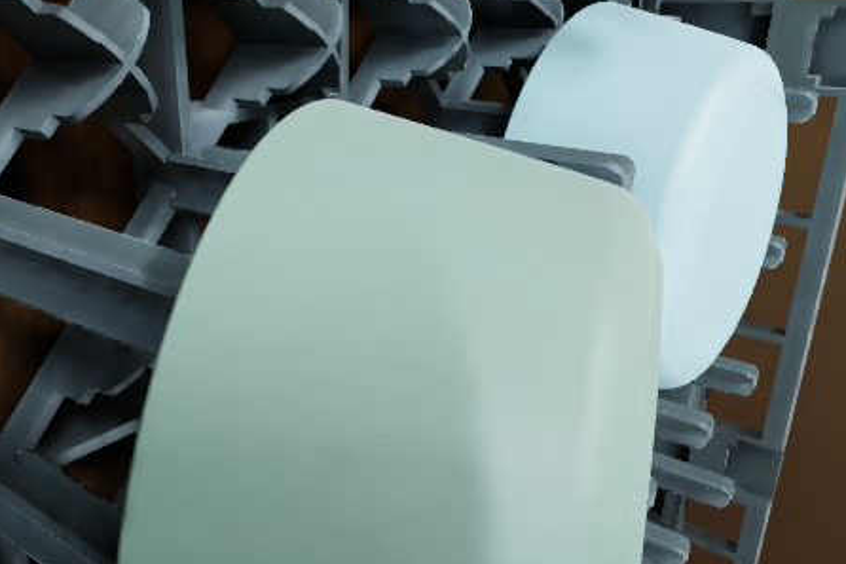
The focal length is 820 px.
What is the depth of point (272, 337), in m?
0.082
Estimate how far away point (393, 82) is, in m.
0.216
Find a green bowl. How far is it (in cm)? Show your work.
Location: (376, 557)
Edge pixels: (136, 437), (648, 489)
Apparent span = √((648 − 136)² + (489 − 437)²) = 515 px
Actual span ≈ 5.1 cm
Depth = focal length × actual span / apparent span = 820 × 5.1 / 515 = 8.1 cm
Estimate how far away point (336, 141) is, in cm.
10.1
